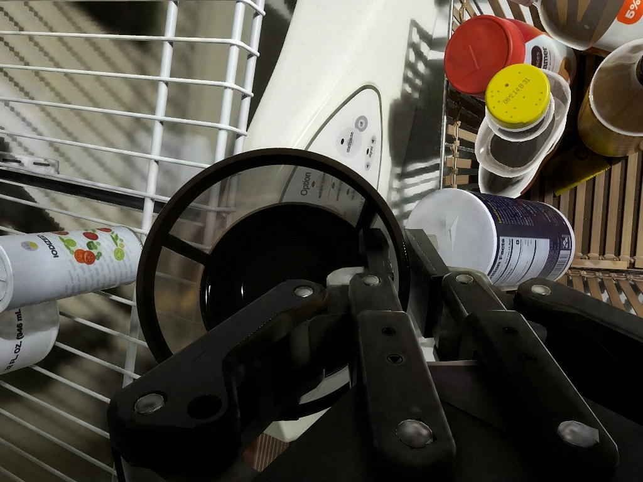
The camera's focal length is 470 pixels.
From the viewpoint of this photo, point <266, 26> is 864 mm away.
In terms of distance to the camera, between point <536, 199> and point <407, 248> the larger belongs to point <536, 199>.
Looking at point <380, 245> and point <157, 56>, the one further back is point <157, 56>.
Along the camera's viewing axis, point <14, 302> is 241 mm out.
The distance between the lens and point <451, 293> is 119 mm.
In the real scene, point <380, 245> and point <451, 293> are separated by 38 mm, point to point.
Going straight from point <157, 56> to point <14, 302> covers 502 mm.
